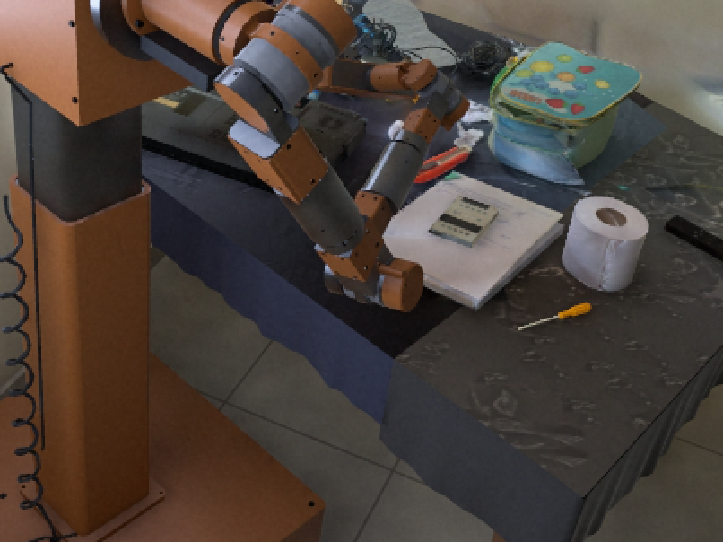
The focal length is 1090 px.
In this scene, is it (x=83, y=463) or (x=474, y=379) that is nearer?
(x=474, y=379)

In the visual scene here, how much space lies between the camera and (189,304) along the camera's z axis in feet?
8.712

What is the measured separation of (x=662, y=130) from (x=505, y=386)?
832 millimetres

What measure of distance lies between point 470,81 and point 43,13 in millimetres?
1123

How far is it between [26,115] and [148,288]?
0.326 metres

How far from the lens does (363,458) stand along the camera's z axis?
2346 millimetres

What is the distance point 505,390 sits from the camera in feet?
4.903

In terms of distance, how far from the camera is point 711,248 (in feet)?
5.839

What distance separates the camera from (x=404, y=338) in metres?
1.551

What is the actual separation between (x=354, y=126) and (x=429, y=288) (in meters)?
0.400

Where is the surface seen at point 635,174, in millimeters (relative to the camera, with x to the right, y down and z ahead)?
(499, -174, 1956)

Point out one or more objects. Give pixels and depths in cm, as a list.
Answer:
- white toilet paper roll (592, 257): 165.5 cm
- colourful lunch bag (566, 76): 191.9 cm
- silver hard drive (470, 214): 172.4 cm

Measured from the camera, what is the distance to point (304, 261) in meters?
1.658

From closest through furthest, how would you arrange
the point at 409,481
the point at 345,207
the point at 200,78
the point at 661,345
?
the point at 200,78 → the point at 345,207 → the point at 661,345 → the point at 409,481

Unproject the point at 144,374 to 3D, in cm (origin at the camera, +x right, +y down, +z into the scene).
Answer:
(-32.9, 15.5, 168.4)

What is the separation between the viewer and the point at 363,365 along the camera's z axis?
61.75 inches

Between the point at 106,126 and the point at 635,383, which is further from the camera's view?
the point at 635,383

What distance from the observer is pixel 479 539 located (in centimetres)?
221.9
